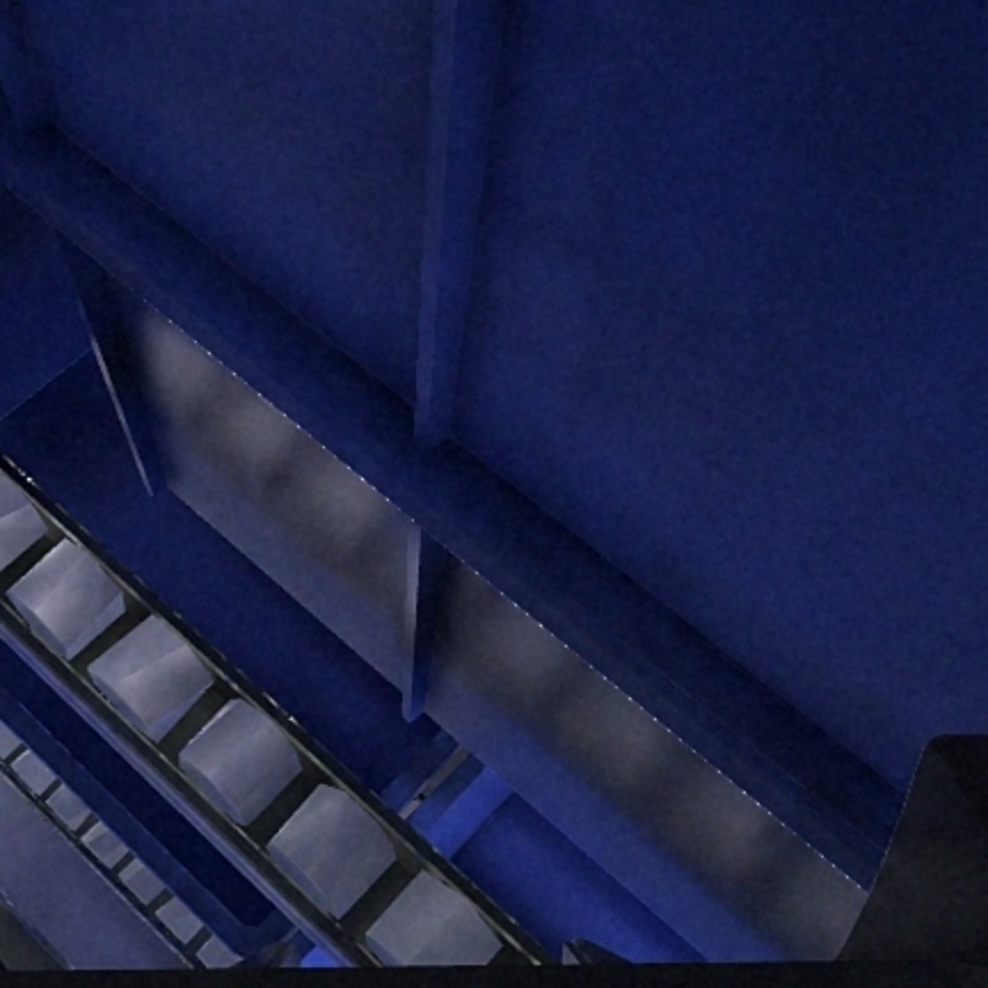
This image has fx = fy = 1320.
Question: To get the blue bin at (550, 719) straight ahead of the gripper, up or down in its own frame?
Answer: Down.

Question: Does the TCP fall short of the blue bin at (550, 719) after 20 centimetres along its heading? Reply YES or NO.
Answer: NO.

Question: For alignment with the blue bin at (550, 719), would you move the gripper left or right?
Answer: Right.

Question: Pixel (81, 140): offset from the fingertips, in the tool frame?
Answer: 2.7 inches to the left, 2.1 inches up and 6.3 inches forward.

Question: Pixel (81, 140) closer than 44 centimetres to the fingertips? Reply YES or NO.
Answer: YES.

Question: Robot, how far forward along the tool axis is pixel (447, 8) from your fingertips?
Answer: 1.8 inches.

